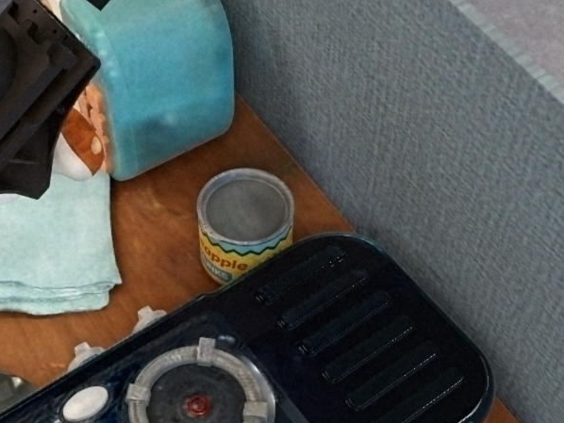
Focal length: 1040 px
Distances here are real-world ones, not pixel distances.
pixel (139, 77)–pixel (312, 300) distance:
190 millimetres
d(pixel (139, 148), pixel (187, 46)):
85 millimetres
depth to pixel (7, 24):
571 millimetres
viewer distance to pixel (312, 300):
667 millimetres
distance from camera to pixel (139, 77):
698 millimetres
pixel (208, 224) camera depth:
707 millimetres
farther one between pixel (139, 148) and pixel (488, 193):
pixel (139, 148)
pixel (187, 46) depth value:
709 millimetres
